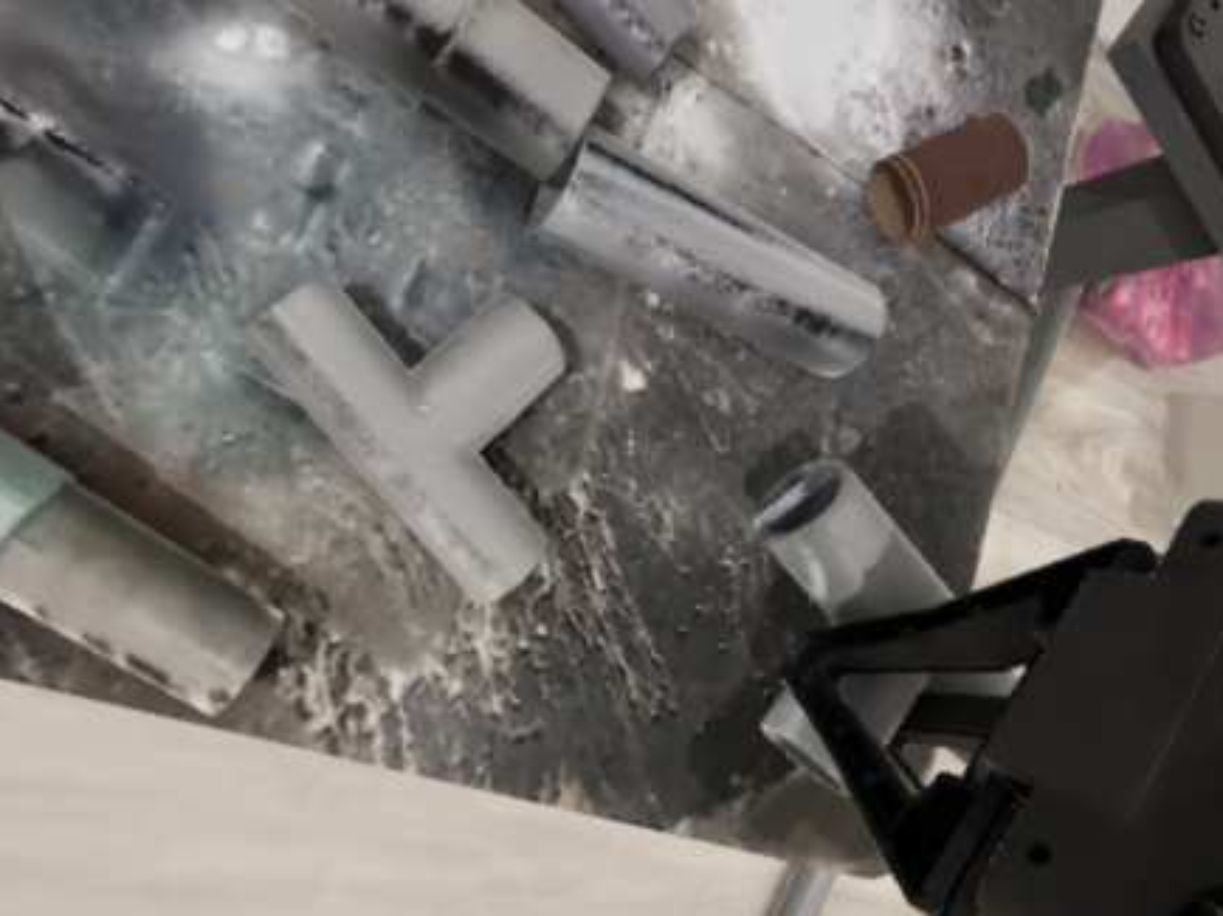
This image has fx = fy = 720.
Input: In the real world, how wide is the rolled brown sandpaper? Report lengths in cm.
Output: 3.1 centimeters
